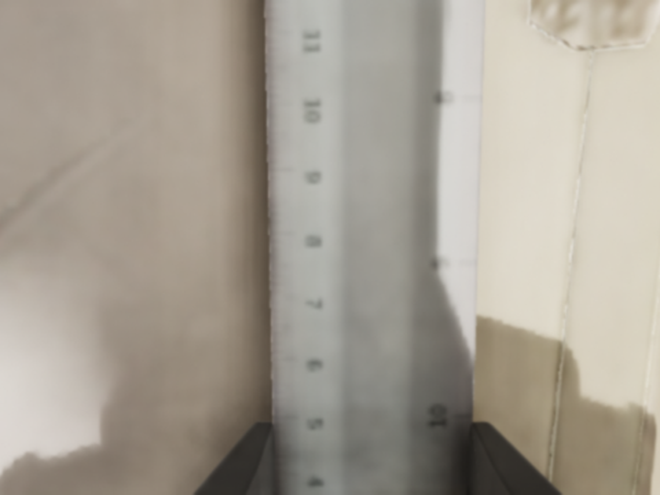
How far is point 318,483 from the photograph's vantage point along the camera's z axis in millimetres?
111

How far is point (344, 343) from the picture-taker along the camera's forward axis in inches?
4.22

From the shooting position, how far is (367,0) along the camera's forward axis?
0.325ft

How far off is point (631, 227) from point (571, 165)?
0.016 m

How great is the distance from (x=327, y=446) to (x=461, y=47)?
0.066 metres

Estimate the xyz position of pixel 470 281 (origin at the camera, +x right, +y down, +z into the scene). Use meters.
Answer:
(0.022, 0.005, 0.105)

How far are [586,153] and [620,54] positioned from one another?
0.018 meters

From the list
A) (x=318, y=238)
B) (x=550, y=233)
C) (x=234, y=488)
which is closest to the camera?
(x=234, y=488)

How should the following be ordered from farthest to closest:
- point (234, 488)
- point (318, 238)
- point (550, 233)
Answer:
point (550, 233) > point (318, 238) > point (234, 488)

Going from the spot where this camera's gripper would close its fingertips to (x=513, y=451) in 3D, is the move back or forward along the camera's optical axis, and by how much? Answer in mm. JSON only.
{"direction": "back", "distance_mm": 17}

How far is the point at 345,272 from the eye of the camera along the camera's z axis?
10.5 cm

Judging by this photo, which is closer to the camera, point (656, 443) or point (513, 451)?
point (513, 451)

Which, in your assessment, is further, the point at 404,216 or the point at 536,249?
the point at 536,249

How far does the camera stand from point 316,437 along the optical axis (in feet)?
0.361

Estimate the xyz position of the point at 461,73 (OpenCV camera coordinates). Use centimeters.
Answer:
(2.0, -2.6, 10.0)

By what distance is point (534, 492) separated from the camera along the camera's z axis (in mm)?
81

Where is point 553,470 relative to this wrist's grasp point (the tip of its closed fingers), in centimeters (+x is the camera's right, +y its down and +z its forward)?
(3.7, 1.0, 1.8)

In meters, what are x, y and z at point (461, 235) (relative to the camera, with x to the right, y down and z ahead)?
(0.021, -0.002, 0.104)

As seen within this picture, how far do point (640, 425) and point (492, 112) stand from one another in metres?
0.066

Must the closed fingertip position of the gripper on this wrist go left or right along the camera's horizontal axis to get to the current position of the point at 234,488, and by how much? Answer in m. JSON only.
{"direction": "left", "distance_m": 0.019}

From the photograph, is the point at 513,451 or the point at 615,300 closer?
the point at 513,451

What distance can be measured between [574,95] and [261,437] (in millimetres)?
80

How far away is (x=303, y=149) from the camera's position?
0.337 ft

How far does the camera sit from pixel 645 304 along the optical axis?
0.364 ft

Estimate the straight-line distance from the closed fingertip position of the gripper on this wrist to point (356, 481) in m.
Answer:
0.006

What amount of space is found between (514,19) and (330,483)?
0.093 meters

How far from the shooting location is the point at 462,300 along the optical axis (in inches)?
4.16
